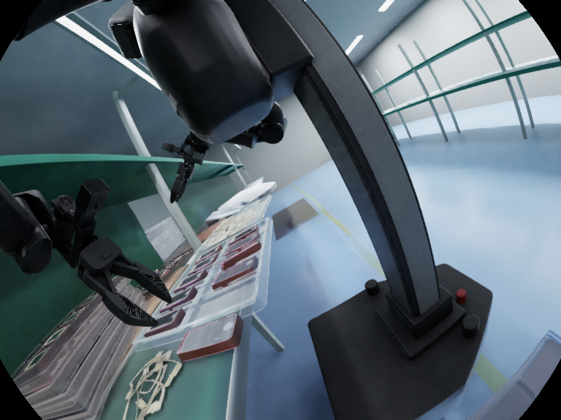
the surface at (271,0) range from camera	28.8 centimetres.
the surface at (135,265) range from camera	32.7 centimetres.
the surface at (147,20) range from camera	21.8 centimetres.
